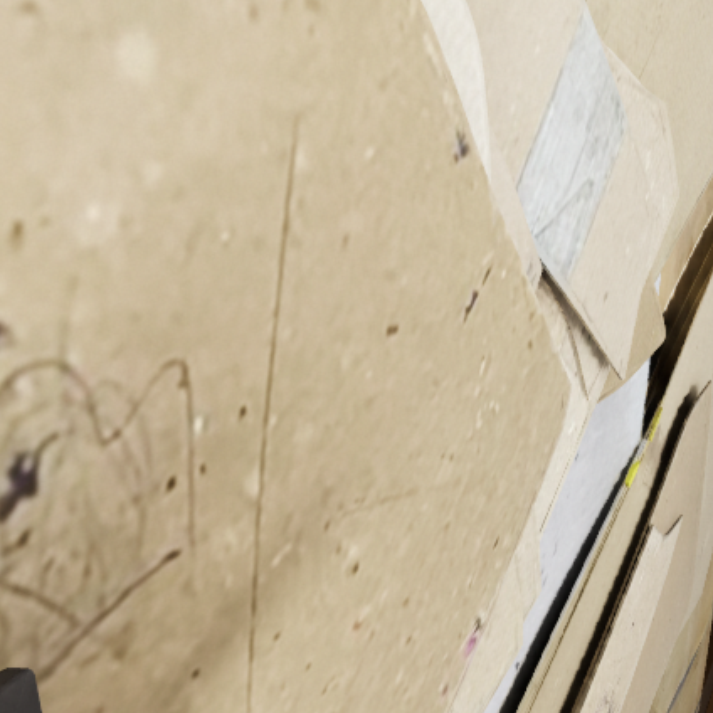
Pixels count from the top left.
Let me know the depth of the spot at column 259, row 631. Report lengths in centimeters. 17.0
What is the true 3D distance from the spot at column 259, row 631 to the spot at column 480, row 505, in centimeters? 8.2
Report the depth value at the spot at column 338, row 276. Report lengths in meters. 0.163
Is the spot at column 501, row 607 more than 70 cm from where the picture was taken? No.
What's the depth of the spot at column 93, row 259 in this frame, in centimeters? 12.0
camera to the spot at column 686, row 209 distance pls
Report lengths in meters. 0.421
